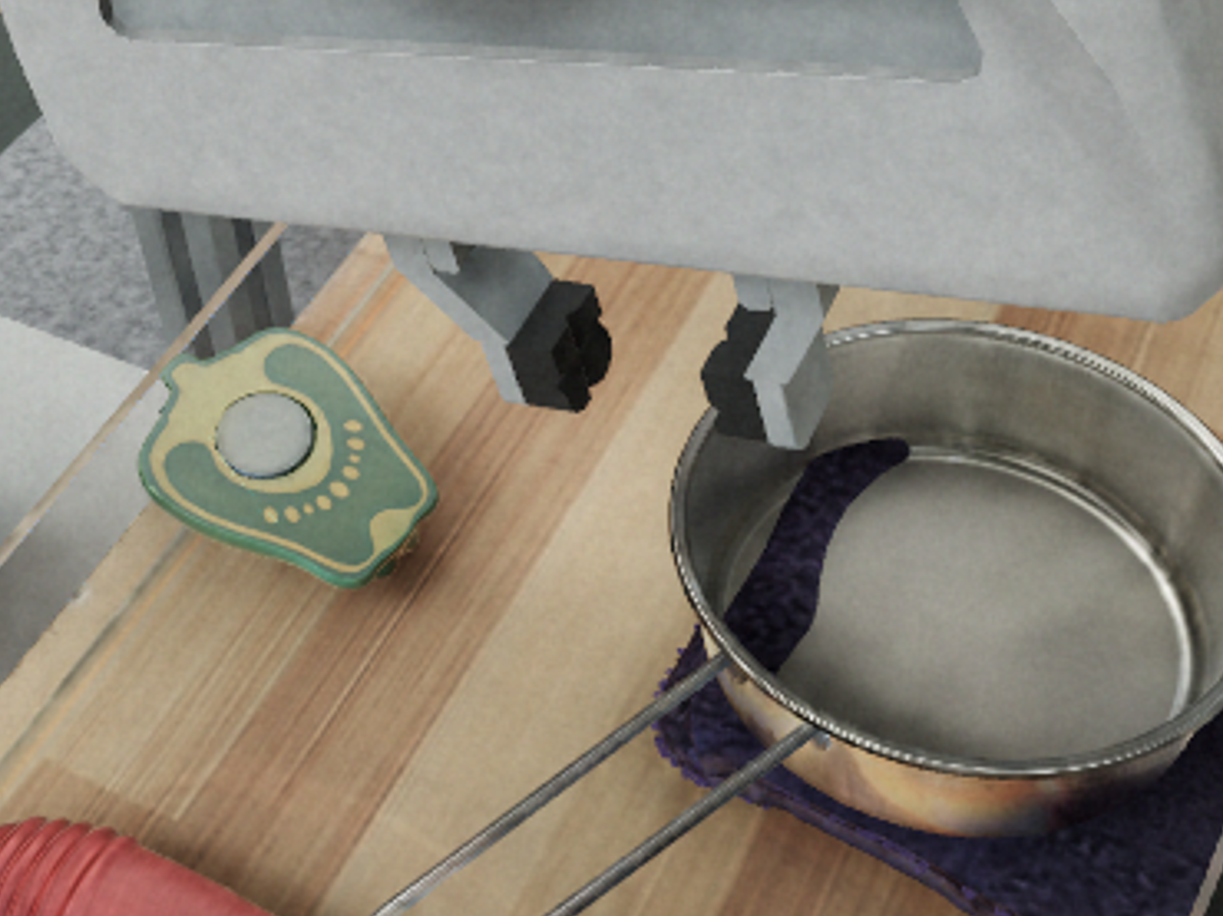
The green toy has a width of six centimetres.
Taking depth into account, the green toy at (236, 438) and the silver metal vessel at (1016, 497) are fifteen centimetres apart.
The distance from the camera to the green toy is thirty-five centimetres.
